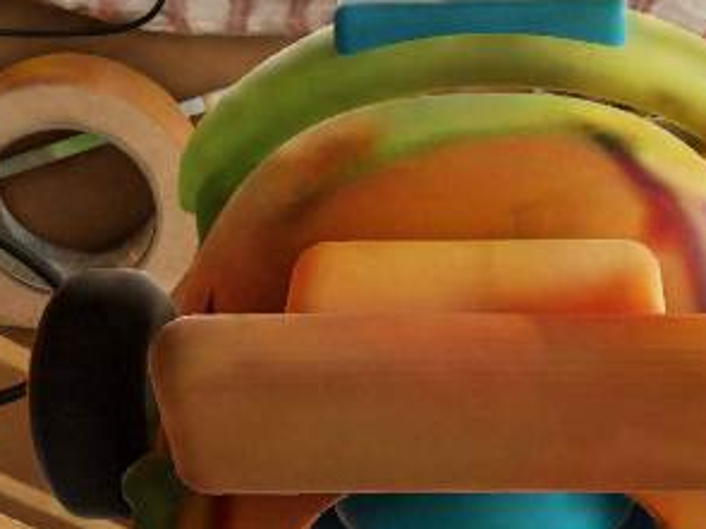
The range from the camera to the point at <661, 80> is 12.5 cm.
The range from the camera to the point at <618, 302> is 9.8 cm.
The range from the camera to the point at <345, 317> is 9.4 cm.
